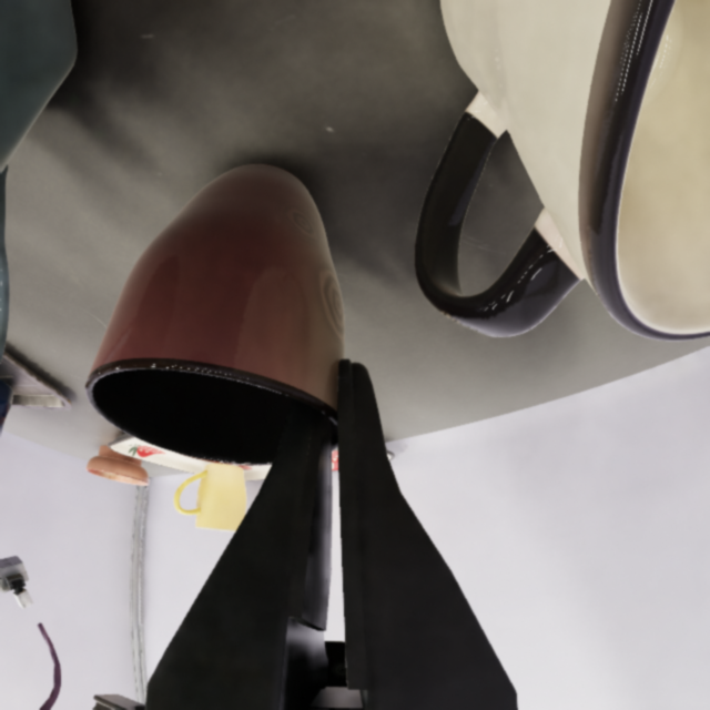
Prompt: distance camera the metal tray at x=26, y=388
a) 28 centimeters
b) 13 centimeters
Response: a) 28 centimeters

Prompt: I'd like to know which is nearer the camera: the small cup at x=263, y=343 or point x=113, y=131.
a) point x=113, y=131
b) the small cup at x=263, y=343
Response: b) the small cup at x=263, y=343

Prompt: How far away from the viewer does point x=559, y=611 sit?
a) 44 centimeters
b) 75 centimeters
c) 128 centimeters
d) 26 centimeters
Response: d) 26 centimeters

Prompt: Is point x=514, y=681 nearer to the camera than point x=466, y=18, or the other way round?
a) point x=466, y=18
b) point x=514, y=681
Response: a) point x=466, y=18

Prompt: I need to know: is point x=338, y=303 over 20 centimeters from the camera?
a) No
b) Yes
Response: a) No

